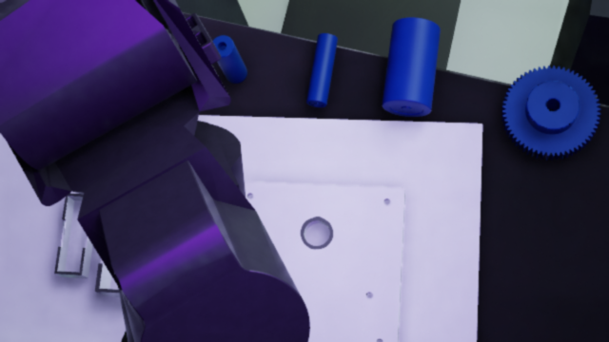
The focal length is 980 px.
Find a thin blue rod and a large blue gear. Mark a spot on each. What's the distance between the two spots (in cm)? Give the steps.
Thin blue rod: at (323, 53), depth ≈ 66.9 cm
Large blue gear: at (525, 114), depth ≈ 64.4 cm
Difference across the image ≈ 13.9 cm
Depth difference = 66.9 − 64.4 = 2.5 cm
Distance = √(difference across the image² + depth difference²) = √(13.9² + 2.5²) = 14.1 cm
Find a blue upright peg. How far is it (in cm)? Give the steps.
Position in the image: (237, 76)
Edges: (218, 64), (239, 54)
Size in the image = √((239 − 218)² + (64 − 54)²) = 23 px
Physical size ≈ 1.5 cm
Distance = focal length × physical size ÷ size in the image = 980 × 1.5 ÷ 23 = 63.9 cm
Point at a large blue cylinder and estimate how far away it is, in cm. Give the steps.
Position in the image: (412, 57)
Edges: (405, 116), (417, 18)
Size in the image = √((417 − 405)² + (116 − 18)²) = 99 px
Physical size ≈ 6.6 cm
Distance = focal length × physical size ÷ size in the image = 980 × 6.6 ÷ 99 = 65.3 cm
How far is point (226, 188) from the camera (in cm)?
34.6
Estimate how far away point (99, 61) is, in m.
0.332
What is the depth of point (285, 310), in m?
0.322
